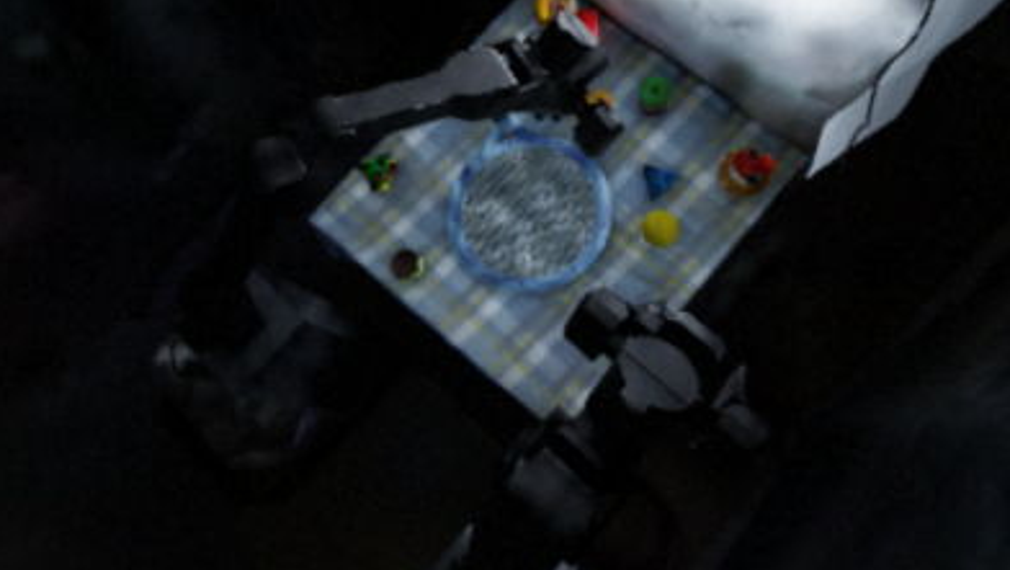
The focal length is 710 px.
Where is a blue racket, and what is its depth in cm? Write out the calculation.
Pixel: (508, 279)
Edge pixels: (494, 286), (566, 140)
Size in pixels = √((566 − 494)² + (286 − 140)²) = 163 px
Physical size ≈ 23.0 cm
Distance from the camera = focal length × physical size / size in pixels = 710 × 23.0 / 163 = 100.2 cm
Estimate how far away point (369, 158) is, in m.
1.054
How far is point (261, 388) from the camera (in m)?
1.034
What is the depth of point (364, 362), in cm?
128.6
